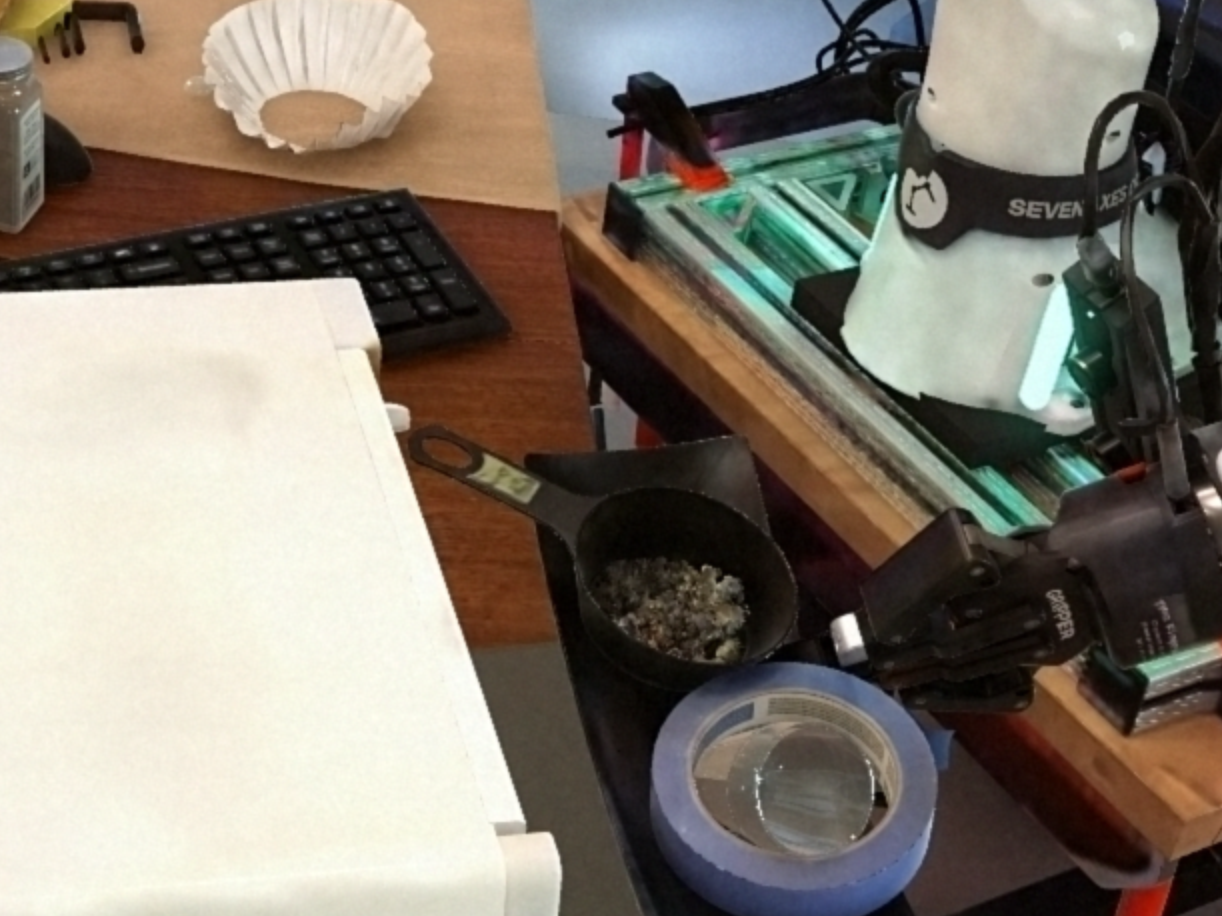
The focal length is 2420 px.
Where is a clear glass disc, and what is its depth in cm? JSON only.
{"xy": [787, 805], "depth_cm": 93.4}
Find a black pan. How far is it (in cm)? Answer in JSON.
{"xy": [665, 529], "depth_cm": 100.2}
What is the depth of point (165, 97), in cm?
155.7
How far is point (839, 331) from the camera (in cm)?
137.6
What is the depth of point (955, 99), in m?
1.25
